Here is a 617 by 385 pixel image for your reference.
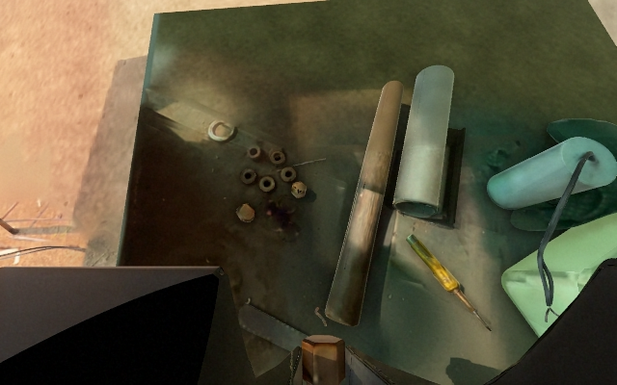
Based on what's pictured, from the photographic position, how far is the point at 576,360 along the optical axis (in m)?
0.018

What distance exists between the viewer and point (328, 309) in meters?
0.239

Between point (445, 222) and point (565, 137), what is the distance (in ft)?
0.598

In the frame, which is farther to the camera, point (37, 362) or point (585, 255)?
point (585, 255)

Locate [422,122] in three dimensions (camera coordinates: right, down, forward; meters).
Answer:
(0.136, -0.083, 0.280)

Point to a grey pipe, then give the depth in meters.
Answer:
(425,114), 0.283 meters

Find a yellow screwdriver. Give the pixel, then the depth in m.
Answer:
[448,285], 0.255 m

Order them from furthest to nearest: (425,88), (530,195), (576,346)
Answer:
(425,88)
(530,195)
(576,346)

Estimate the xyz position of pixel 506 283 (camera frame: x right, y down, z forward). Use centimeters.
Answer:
(22.0, 10.1, 26.2)

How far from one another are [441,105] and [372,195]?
0.141 metres

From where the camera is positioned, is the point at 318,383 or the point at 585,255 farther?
the point at 585,255

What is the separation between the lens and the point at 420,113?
11.31 inches

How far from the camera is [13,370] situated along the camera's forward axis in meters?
0.021

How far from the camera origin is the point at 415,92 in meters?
0.313

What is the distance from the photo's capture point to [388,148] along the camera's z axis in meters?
0.284

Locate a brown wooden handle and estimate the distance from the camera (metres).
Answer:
(353, 253), 0.247 metres

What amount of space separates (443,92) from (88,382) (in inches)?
14.00

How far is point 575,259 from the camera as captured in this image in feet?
0.717

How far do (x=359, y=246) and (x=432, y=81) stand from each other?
228mm

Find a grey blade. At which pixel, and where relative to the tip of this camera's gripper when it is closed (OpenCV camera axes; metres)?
(259, 318), offset (-0.060, 0.071, 0.154)

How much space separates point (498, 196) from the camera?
28.5cm
